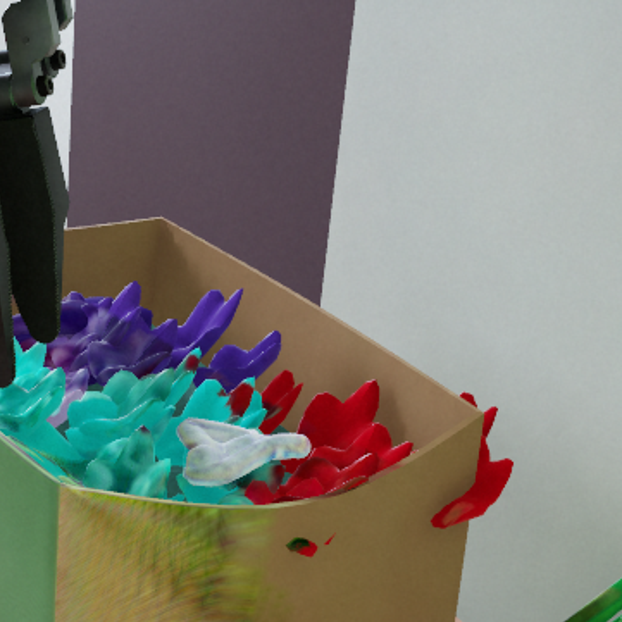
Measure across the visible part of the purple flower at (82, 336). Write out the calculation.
True span ≈ 4.1 cm
Opposite edges: (51, 356), (139, 302)
Apparent span = √((139 − 51)² + (356 − 302)²) = 103 px
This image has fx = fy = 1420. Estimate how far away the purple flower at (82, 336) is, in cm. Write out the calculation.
Depth = focal length × true span / apparent span = 1420 × 4.1 / 103 = 56.5 cm
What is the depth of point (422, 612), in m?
0.507
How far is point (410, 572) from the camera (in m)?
0.496
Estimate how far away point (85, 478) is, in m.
0.457
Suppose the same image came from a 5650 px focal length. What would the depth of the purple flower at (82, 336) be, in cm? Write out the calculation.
Depth = focal length × true span / apparent span = 5650 × 4.1 / 103 = 224.9 cm
